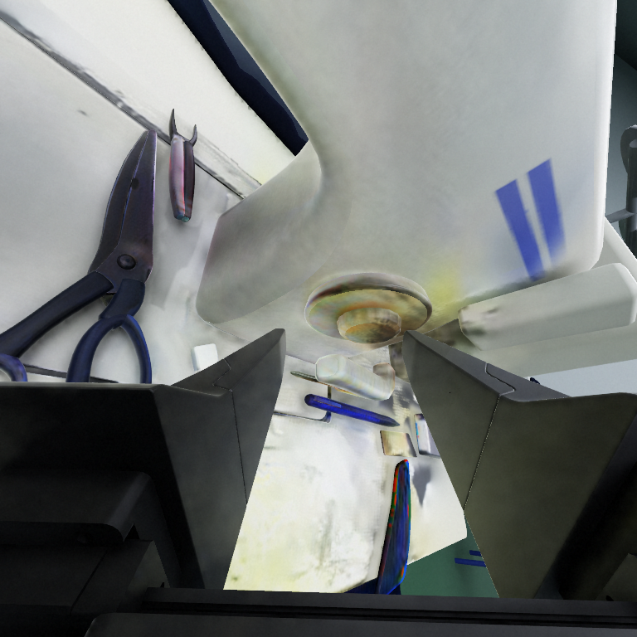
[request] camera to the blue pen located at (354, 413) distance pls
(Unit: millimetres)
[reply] About 265 millimetres from the camera.
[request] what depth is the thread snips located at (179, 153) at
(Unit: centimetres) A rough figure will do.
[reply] That's 20 centimetres.
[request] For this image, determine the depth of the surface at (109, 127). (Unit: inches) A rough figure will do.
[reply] I'd estimate 7 inches.
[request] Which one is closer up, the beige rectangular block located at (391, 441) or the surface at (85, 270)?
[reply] Closer: the surface at (85, 270)
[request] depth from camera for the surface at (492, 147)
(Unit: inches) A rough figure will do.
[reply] I'd estimate 3 inches.
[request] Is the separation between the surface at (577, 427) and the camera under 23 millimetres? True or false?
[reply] False
